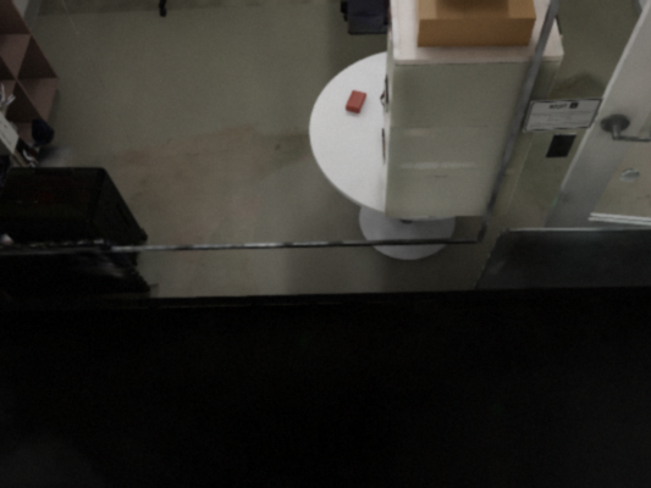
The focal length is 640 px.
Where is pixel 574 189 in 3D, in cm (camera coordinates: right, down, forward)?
(106.3, -23.2, 271.8)

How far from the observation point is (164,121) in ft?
12.341

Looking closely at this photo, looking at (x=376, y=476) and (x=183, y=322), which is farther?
(x=183, y=322)

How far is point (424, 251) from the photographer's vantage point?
3226 millimetres

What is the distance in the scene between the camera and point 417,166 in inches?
86.24

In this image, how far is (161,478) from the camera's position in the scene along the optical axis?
9.063 ft

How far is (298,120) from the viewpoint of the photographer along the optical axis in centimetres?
371.1

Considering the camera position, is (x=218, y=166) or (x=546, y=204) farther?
(x=218, y=166)

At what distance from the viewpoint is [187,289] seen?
3206mm

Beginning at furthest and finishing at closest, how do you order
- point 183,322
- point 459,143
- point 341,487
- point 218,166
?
point 218,166 > point 183,322 > point 341,487 > point 459,143

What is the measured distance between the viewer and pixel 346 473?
8.954 ft

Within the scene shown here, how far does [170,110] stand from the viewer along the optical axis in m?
3.801

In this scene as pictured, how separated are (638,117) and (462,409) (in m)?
1.408

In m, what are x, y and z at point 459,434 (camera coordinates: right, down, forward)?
(0.586, 0.833, 2.782)

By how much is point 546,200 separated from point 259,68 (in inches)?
73.75

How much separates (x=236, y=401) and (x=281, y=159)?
4.515 feet

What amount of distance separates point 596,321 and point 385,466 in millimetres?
1210
